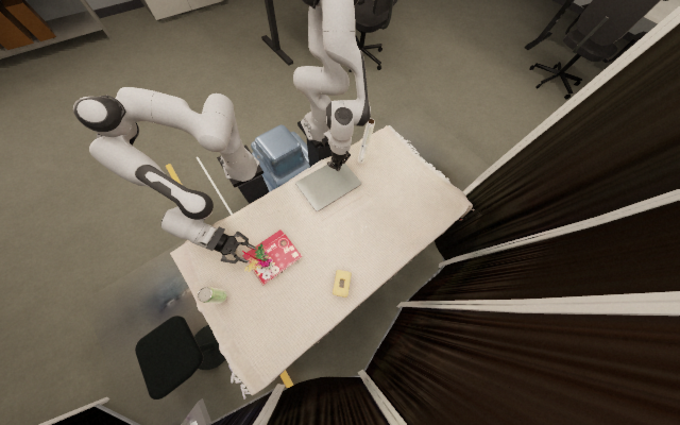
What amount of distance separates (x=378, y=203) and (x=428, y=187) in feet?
1.03

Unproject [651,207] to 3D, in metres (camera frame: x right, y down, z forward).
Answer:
(0.945, -0.014, 0.676)

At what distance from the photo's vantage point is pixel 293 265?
3.403ft

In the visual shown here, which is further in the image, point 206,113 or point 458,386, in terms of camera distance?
point 206,113

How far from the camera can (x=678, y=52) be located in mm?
593

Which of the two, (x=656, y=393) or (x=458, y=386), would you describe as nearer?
(x=656, y=393)

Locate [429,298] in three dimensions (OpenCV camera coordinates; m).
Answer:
(0.526, 0.501, 1.306)

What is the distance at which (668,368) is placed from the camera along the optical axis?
0.33 meters

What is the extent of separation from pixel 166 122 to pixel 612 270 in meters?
1.40

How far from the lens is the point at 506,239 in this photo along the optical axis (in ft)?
3.94

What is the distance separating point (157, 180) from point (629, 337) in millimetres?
1230

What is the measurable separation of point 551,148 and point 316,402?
1.47 m

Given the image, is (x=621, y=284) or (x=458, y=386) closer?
(x=621, y=284)

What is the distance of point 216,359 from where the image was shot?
145.8cm

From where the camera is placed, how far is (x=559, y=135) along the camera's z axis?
89.3cm

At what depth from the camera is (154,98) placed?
0.77m

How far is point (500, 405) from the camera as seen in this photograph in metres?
0.49
